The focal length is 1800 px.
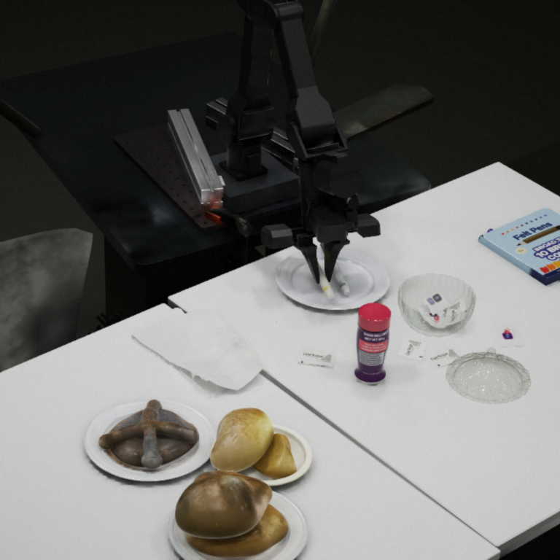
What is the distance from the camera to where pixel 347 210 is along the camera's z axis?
284.3 cm

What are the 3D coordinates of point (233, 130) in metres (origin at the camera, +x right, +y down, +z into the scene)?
(-0.079, -0.254, 3.054)

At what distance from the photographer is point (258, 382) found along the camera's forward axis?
2733 millimetres

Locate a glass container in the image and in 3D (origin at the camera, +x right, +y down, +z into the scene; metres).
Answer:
(453, 287), at (0.280, 0.012, 2.897)

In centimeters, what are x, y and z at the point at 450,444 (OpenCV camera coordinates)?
(24.9, 24.0, 262.2)

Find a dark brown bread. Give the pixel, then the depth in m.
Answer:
(171, 433), 2.560 m

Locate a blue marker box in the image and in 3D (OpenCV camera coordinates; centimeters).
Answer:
[519, 241], at (40.8, -6.5, 306.3)

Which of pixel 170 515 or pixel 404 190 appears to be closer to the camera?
pixel 170 515

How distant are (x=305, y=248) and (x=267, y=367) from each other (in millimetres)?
221

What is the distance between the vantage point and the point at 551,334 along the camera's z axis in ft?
9.401

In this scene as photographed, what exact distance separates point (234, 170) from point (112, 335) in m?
0.451

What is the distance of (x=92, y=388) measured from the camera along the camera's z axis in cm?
270.7

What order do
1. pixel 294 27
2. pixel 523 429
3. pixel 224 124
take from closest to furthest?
pixel 523 429 < pixel 294 27 < pixel 224 124

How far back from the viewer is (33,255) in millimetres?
2989

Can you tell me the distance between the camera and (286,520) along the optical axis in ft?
8.010

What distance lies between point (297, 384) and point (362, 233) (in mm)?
302

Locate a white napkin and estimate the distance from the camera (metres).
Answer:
(205, 354), 2.777 metres

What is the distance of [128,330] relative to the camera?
2836 mm

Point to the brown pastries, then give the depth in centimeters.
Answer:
[203,511], 236.7 centimeters

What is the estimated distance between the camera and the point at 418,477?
2.557m

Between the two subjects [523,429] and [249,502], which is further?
[523,429]

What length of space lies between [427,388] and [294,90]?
0.517 metres

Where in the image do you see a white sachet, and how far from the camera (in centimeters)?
[442,357], 279.8 centimeters
